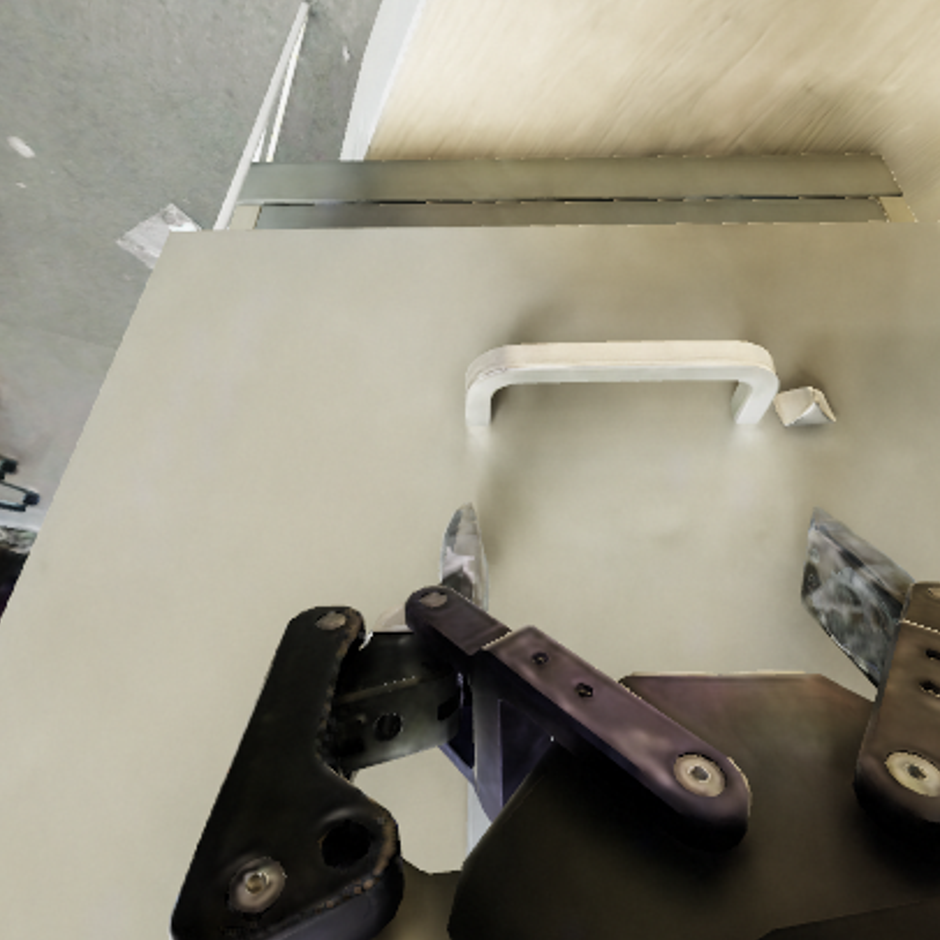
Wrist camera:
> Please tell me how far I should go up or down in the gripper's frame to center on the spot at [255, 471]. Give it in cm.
up by 1.4
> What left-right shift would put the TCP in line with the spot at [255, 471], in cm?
left by 11.3
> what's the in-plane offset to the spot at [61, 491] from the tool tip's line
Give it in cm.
left by 17.2, up by 0.8
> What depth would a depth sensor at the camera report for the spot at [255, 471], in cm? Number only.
17.9
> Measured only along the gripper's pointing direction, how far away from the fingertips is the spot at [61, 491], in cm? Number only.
0.9
